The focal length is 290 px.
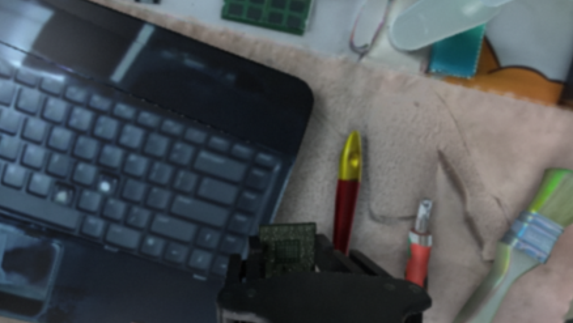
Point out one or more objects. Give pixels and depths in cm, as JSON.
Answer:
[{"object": "paint brush", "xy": [544, 221], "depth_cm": 29.3}, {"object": "translucent spray bottle", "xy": [417, 28], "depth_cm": 22.6}]

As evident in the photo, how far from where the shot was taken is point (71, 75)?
179mm

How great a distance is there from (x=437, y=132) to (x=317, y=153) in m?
0.10

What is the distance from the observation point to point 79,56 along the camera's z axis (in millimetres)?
179

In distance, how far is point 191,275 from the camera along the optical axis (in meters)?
0.22

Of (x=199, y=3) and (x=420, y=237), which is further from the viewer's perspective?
(x=420, y=237)

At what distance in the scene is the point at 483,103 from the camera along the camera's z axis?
11.02 inches

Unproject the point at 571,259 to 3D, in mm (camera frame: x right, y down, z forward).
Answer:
(255, 89, 324)

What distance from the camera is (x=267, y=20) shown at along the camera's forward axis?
228mm

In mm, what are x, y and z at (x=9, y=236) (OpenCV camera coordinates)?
(-208, 56, 186)

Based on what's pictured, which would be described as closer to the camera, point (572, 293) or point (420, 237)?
point (420, 237)

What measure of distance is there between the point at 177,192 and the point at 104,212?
0.06 metres

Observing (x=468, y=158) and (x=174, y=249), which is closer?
(x=174, y=249)

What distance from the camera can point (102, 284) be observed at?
20.8cm

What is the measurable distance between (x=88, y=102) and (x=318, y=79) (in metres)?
0.18

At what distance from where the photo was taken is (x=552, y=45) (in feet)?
0.95

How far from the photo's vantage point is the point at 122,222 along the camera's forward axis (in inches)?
7.97

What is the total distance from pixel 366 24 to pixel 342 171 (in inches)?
4.82
